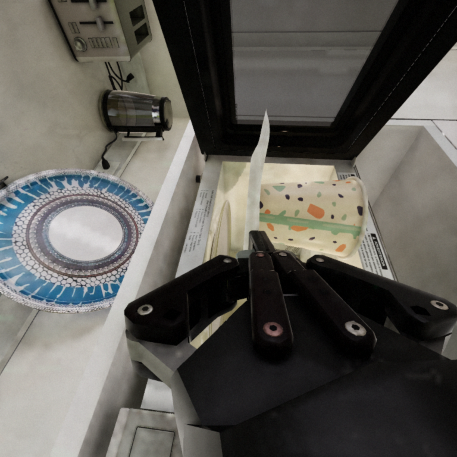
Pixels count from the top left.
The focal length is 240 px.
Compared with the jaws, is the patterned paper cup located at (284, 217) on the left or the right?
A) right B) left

A) right

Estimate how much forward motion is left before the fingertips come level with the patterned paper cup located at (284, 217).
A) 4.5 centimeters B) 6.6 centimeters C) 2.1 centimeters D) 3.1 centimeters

B) 6.6 centimeters

